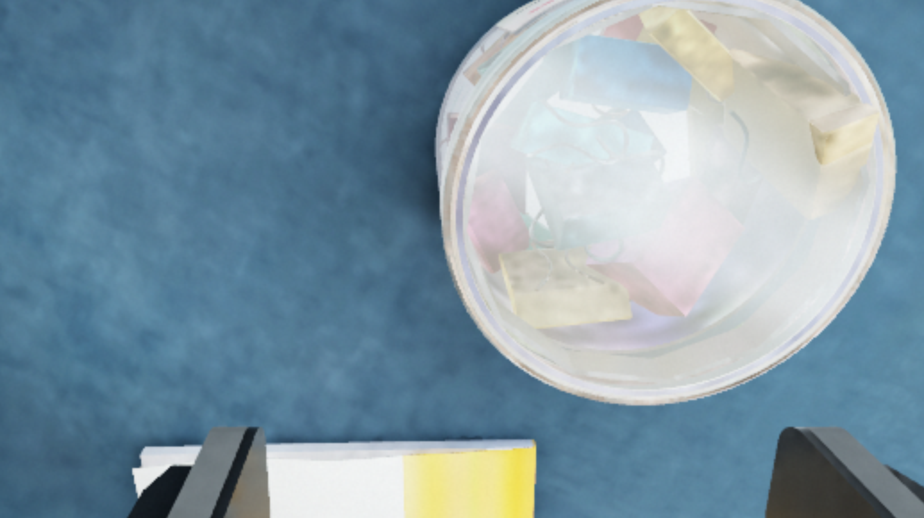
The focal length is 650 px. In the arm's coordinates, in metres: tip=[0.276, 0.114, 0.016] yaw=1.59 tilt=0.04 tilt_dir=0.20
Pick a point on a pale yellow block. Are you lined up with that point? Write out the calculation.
Pale yellow block: pixel (839, 134)
Where the gripper would land: (480, 307)
Offset right in the picture ≈ 0.073 m
Offset up in the picture ≈ 0.041 m
Picture right, in the arm's axes = (cos(yaw), sin(yaw)) = (cos(1.59), sin(1.59)) = (-0.019, 1.000)
Picture up, in the arm's axes = (-sin(yaw), cos(yaw)) = (-1.000, -0.019)
Move = offset right × picture right + offset up × picture up = 0.073 × (-0.019, 1.000) + 0.041 × (-1.000, -0.019) = (-0.042, 0.072) m
Target = tip + move = (0.276, 0.114) + (-0.042, 0.072) = (0.234, 0.186) m
Distance to move = √((-0.042)² + 0.072²) = 0.083 m
Lined up (within 0.02 m)? 0.083 ≥ 0.02, so no
